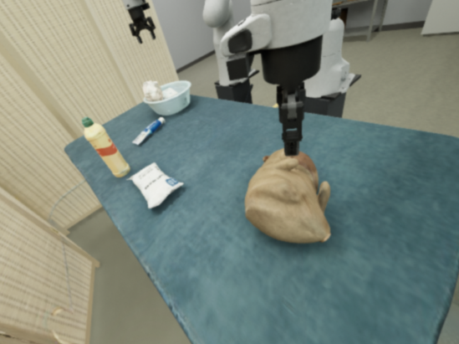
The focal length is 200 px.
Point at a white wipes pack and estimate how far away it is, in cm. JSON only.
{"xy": [155, 194], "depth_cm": 57.1}
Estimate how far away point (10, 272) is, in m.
0.797
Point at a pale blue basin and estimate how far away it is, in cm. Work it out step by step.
Pixel: (171, 102)
Endpoints: (153, 110), (191, 84)
Apparent size = sqrt((191 - 153)**2 + (110 - 84)**2) = 46 px
Actual size ~ 23.2 cm
Depth = focal length * actual size / apparent size = 200 * 23.2 / 46 = 100.9 cm
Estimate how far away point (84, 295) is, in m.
1.123
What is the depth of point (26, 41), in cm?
113.0
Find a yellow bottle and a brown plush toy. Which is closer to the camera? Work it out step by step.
Yellow bottle: pixel (109, 147), depth ~ 67.0 cm
Brown plush toy: pixel (293, 182), depth ~ 36.1 cm
Compare the depths: 36.1 < 67.0
Closer to the camera: brown plush toy
